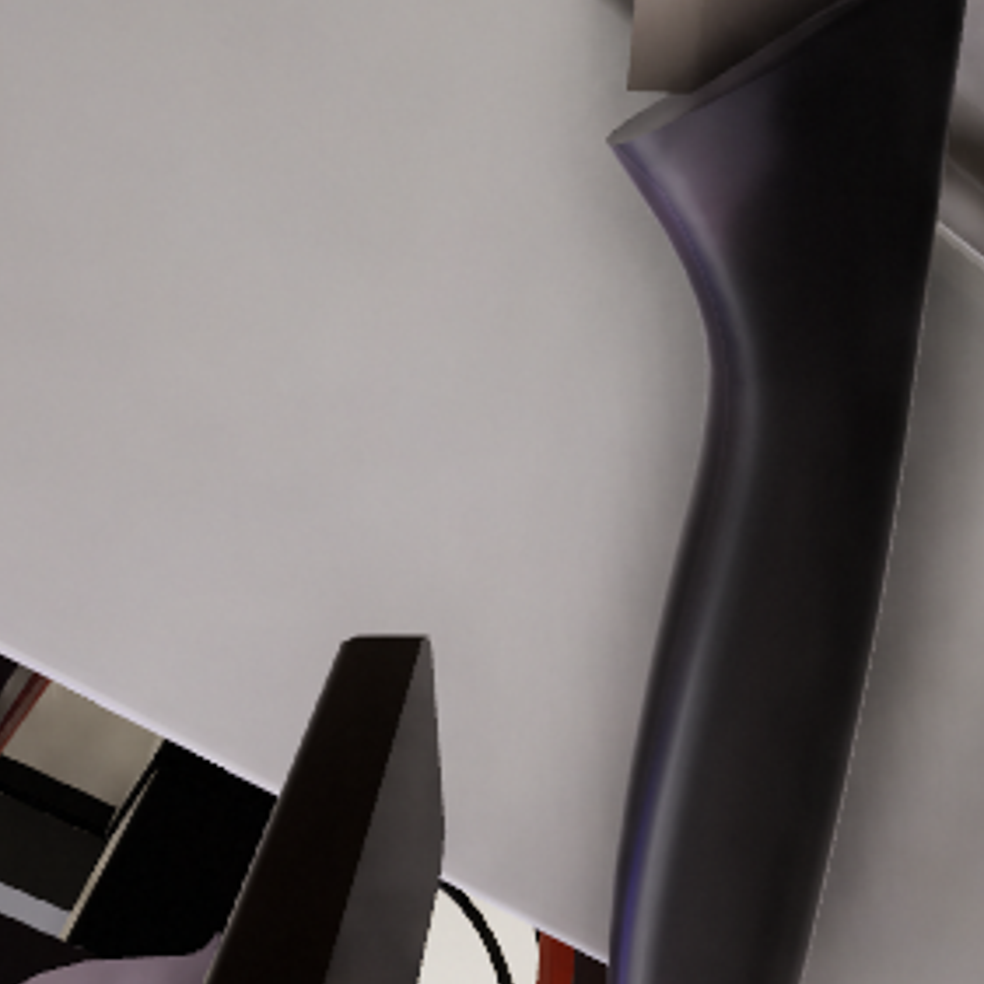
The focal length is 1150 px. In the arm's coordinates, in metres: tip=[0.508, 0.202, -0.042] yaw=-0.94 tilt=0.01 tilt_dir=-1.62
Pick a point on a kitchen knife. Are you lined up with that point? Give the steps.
Kitchen knife: at (758, 22)
Spot straight below the gripper: (700, 580)
Error right in the image ≈ 0.004 m
Error up in the image ≈ 0.049 m
Image right, in the arm's axes = (cos(yaw), sin(yaw)) = (cos(-0.94), sin(-0.94)) = (0.590, -0.808)
Image up, in the arm's axes = (-sin(yaw), cos(yaw)) = (0.808, 0.590)
Move = error right × image right + error up × image up = 0.004 × (0.590, -0.808) + 0.049 × (0.808, 0.590) = (0.042, 0.026) m
Target = tip + move = (0.508, 0.202) + (0.042, 0.026) = (0.550, 0.228) m
Distance to move = √(0.042² + 0.026²) = 0.049 m
Lined up (within 0.02 m)? 0.049 ≥ 0.02, so no
